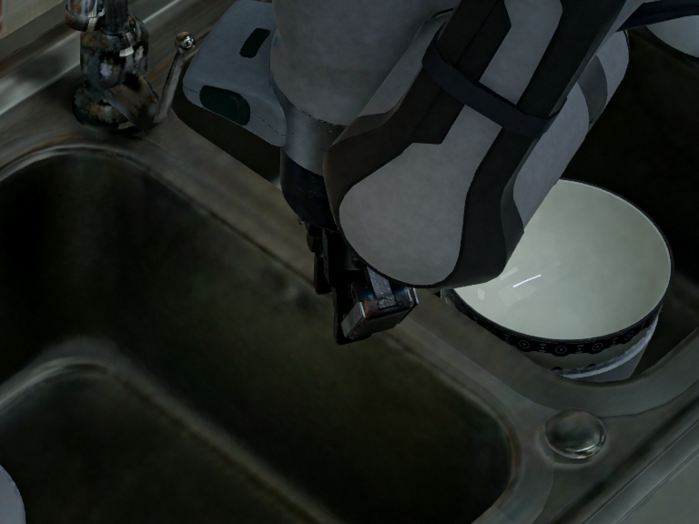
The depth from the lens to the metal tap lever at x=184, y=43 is 1.62 meters.
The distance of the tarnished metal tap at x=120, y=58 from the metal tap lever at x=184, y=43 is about 0.06 meters.
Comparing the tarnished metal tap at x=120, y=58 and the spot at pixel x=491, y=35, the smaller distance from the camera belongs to the spot at pixel x=491, y=35.
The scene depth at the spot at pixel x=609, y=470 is 1.55 meters.
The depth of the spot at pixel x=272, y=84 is 1.41 meters.
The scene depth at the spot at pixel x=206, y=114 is 1.82 meters.
